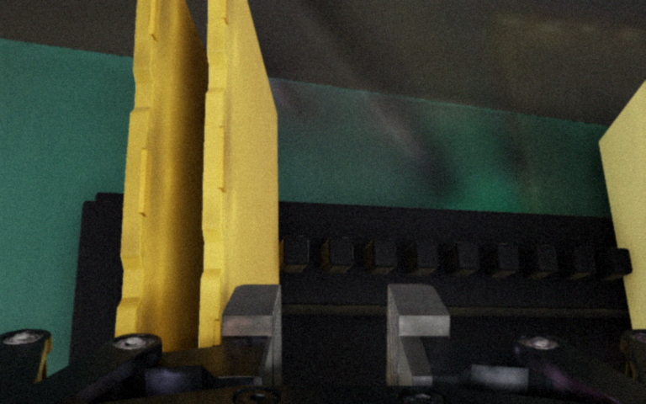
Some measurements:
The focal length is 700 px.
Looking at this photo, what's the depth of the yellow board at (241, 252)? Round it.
From where the picture was taken, the yellow board at (241, 252) is about 0.17 metres away.
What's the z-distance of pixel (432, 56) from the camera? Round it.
Along the camera's viewing axis, pixel (432, 56) is 0.34 metres out.
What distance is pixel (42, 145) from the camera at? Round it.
The depth of pixel (42, 145) is 0.28 metres.
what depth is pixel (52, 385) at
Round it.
Seen from the camera, pixel (52, 385) lies at a depth of 0.08 metres.
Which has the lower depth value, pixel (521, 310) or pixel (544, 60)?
Between pixel (521, 310) and pixel (544, 60), the one more in the foreground is pixel (521, 310).
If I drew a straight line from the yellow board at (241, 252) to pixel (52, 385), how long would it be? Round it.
The real-world distance between the yellow board at (241, 252) and pixel (52, 385) is approximately 0.10 metres.
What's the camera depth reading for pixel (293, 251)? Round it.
From the viewpoint of this photo, pixel (293, 251) is 0.25 metres away.
